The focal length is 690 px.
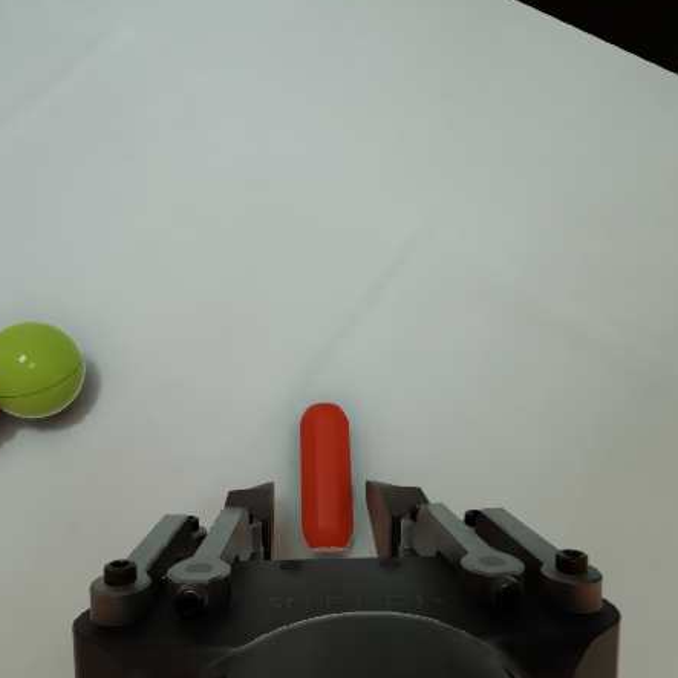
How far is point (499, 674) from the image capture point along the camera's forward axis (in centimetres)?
8.5

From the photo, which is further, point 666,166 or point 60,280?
point 666,166

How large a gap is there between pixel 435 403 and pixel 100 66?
0.739 feet

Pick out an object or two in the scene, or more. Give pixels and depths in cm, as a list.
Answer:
- green ball [37,386]: 22.7 cm
- red stick [323,502]: 22.6 cm

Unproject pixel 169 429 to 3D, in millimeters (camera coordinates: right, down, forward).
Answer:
(-63, 34, 253)

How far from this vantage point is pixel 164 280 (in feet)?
0.922

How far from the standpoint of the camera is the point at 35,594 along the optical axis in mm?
224

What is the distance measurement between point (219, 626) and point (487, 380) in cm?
18.0

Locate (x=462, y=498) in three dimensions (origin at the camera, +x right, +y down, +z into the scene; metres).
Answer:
(0.045, 0.058, 0.248)

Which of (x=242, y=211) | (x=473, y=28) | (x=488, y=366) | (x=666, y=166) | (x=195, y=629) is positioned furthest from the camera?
(x=473, y=28)

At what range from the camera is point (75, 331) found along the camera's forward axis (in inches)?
10.57

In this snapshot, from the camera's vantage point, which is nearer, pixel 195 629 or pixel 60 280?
pixel 195 629

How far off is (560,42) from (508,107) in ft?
0.176

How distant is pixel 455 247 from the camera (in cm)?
29.6

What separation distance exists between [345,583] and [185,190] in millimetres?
217

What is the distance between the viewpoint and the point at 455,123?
327 millimetres

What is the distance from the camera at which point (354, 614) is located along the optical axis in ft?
0.289

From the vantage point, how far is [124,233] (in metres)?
0.290
